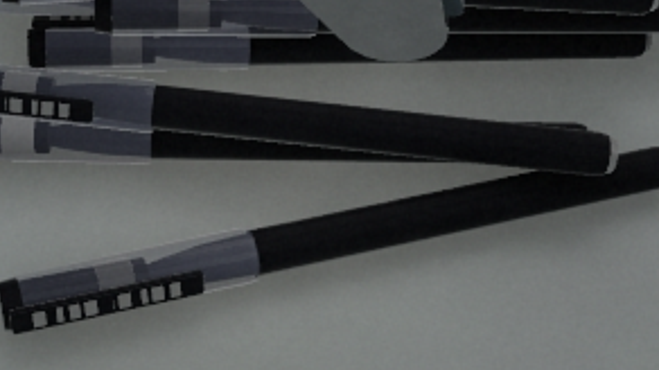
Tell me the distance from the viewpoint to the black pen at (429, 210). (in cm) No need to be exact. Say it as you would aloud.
twenty-eight centimetres
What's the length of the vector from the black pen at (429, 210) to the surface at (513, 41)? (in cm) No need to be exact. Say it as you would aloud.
six centimetres
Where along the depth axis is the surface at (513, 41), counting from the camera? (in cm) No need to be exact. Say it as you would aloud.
thirty-two centimetres
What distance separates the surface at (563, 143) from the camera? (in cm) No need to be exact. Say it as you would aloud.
twenty-eight centimetres
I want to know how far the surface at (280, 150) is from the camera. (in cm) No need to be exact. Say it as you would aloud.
twenty-nine centimetres
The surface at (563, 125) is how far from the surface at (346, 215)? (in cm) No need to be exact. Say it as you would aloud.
six centimetres
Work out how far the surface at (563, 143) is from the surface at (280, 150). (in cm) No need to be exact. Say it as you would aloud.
six centimetres
